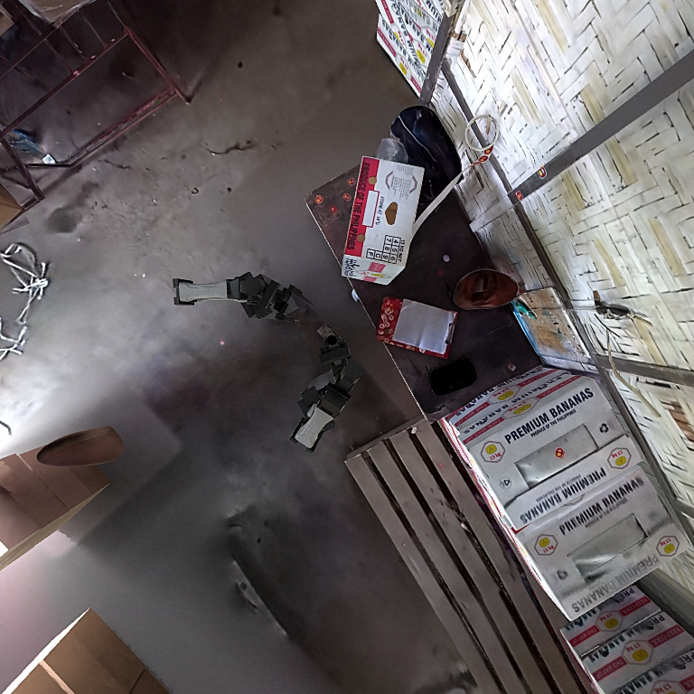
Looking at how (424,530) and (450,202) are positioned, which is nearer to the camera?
(450,202)

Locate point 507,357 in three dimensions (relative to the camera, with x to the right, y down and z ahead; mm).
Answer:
(747, 48, 2031)

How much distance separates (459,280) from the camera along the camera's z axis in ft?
6.614

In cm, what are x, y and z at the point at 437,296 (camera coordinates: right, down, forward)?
(42.0, -23.2, 201.6)

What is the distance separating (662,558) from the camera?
61.88 inches

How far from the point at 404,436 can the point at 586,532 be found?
3.583ft

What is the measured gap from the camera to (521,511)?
1.565 metres

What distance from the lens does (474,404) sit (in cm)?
195.6

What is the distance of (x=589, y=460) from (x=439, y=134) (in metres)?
1.356

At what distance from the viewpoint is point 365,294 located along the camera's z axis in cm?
200.8

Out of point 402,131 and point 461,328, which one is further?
point 461,328

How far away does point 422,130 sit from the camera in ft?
5.664

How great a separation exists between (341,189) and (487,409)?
1173 millimetres

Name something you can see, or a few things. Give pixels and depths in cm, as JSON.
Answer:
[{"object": "clipboard", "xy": [414, 324], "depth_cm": 200.4}, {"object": "reddish-brown pouch", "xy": [469, 288], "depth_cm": 186.6}, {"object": "wooden pallet", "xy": [428, 506], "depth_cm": 253.7}, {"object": "banana carton", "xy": [538, 450], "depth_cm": 155.5}]

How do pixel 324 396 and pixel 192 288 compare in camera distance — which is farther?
pixel 192 288

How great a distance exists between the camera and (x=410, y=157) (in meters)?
1.796

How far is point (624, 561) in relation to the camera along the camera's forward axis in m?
1.570

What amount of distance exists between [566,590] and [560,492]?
36.3 cm
